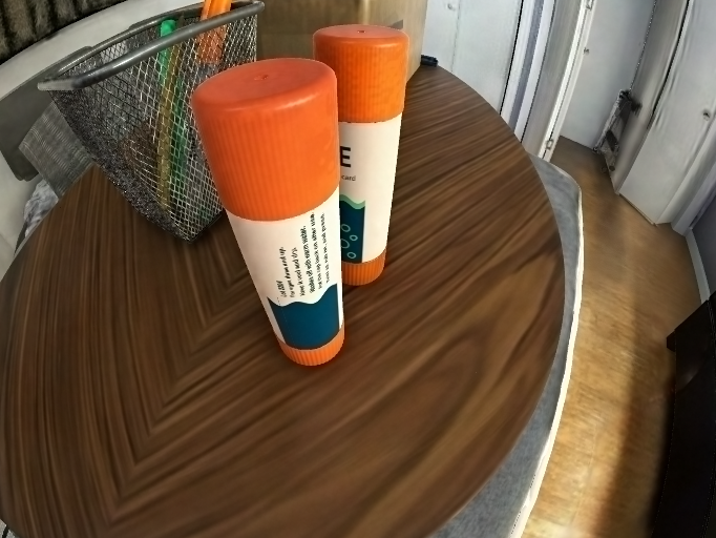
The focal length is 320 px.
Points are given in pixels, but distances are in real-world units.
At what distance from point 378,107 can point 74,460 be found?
186 millimetres

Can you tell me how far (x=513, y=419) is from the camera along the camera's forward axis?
0.360 ft

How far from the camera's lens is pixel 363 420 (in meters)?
0.111

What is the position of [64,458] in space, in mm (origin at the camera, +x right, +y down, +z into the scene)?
(-133, 88, 84)

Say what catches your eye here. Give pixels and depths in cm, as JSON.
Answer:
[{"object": "mesh container", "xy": [148, 201], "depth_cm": 13.7}, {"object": "orange glue stick", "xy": [294, 270], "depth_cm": 7.4}]

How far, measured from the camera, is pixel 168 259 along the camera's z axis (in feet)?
0.511

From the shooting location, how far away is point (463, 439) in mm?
106

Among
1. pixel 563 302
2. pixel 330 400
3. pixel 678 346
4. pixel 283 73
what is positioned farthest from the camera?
pixel 678 346

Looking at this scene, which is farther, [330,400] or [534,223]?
[534,223]

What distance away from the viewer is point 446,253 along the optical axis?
0.161 meters

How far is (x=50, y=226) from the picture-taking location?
174 millimetres

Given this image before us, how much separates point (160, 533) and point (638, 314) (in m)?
1.900

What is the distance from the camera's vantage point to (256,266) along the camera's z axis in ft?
0.245

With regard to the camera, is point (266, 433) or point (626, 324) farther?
point (626, 324)

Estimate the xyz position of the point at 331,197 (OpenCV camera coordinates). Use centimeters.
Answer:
(-0.6, -1.5, 6.6)

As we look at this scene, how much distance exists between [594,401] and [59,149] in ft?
7.381

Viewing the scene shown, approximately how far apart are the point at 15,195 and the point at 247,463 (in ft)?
6.019

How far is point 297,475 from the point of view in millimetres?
97
